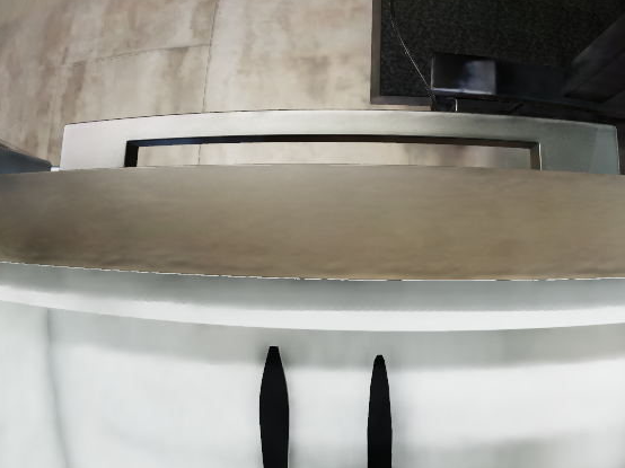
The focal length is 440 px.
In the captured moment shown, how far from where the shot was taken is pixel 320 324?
0.095 m

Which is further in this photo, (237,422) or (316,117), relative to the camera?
(237,422)

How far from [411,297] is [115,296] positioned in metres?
0.071

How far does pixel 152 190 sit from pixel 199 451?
0.513 feet

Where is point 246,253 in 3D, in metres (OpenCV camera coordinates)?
(-0.011, 0.003, 0.075)

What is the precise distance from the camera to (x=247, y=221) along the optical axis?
0.075 m

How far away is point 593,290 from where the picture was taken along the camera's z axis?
0.087 metres

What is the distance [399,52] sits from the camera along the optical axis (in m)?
0.883

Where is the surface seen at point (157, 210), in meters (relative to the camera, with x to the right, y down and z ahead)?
(-0.028, -0.004, 0.077)

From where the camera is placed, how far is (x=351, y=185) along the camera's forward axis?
0.073 metres

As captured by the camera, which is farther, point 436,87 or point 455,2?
point 455,2

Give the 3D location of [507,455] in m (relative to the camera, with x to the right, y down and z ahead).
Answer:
(0.085, 0.102, 0.168)

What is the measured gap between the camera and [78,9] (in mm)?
1012

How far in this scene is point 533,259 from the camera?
0.068 meters

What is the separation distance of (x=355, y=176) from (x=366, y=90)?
881 millimetres

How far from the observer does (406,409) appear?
0.573 feet

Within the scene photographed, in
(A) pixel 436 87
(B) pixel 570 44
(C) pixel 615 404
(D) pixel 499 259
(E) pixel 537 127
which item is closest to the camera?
(D) pixel 499 259

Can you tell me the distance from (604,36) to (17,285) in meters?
0.762

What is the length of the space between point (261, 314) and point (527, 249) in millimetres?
58

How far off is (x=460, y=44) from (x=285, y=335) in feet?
2.915

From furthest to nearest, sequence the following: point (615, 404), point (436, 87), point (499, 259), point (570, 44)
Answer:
point (570, 44), point (436, 87), point (615, 404), point (499, 259)

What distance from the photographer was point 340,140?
0.498ft
